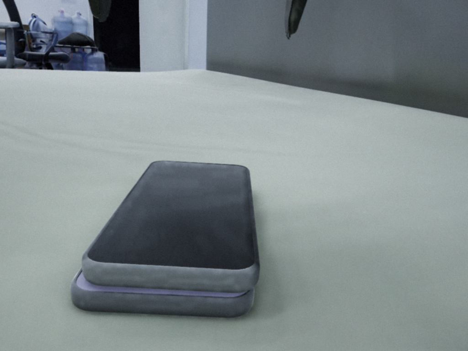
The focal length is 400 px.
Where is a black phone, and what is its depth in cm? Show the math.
Pixel: (182, 217)
Opposite edges: (106, 221), (255, 229)
Size in the image = sqrt((255 - 106)^2 + (229 - 221)^2) = 149 px
True size ≈ 7.4 cm
Distance = focal length * true size / size in the image = 400 * 7.4 / 149 = 19.9 cm
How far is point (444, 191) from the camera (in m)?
0.340
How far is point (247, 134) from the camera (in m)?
0.515
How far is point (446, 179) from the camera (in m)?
0.377
